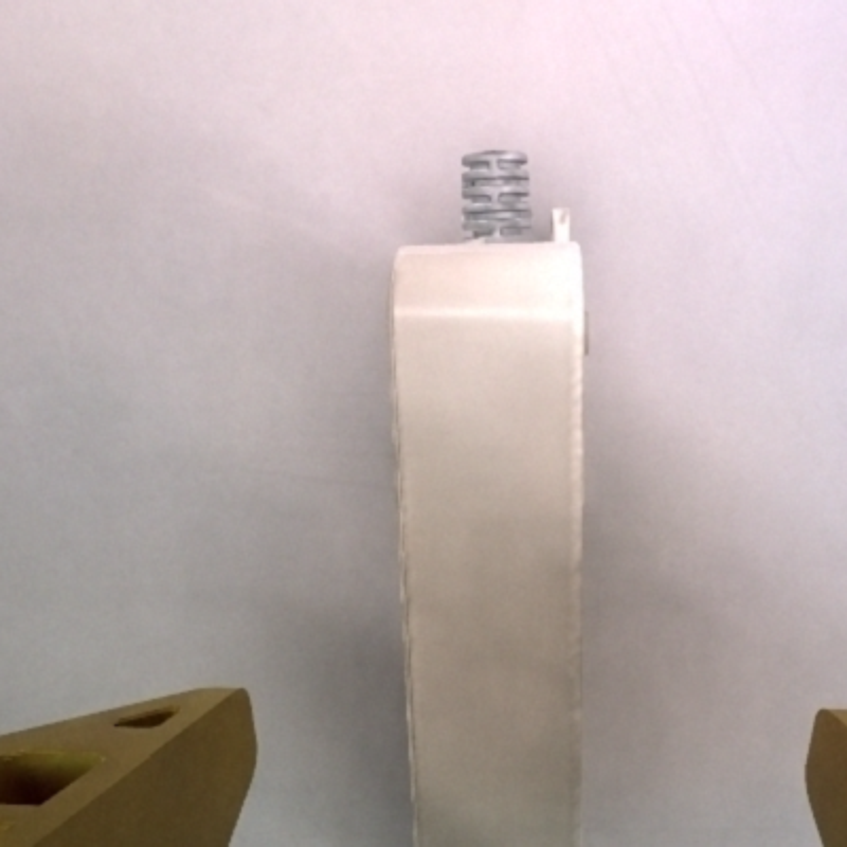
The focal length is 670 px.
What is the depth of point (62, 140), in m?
0.16
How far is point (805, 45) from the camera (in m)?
0.15
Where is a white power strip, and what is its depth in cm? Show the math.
Location: (500, 509)
Endpoints: (395, 498), (584, 498)
Span in the image = 584 − 395 = 189 px
Actual span ≈ 2.7 cm
Distance = focal length × actual span ÷ span in the image = 670 × 2.7 ÷ 189 = 9.6 cm
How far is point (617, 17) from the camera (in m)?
0.15
